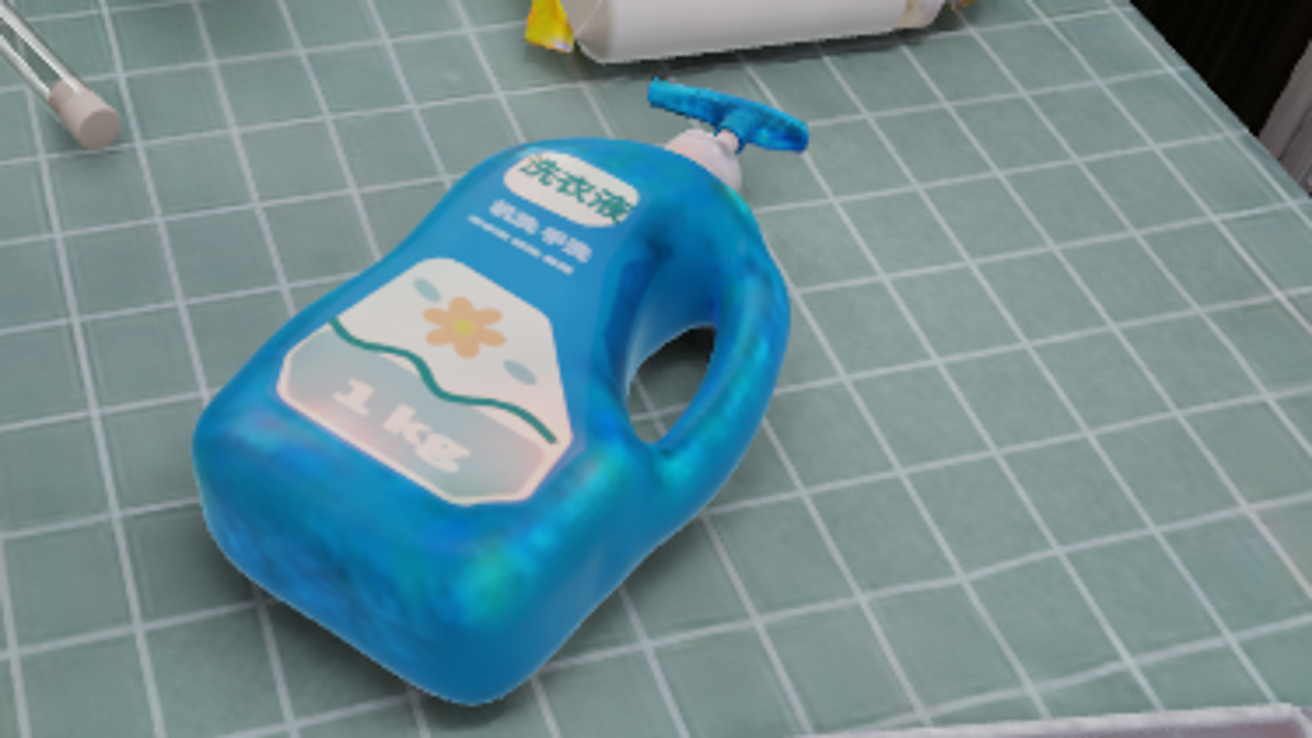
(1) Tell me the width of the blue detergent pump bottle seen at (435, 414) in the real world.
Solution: 12.7 cm
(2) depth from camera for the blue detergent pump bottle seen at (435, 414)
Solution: 48.8 cm
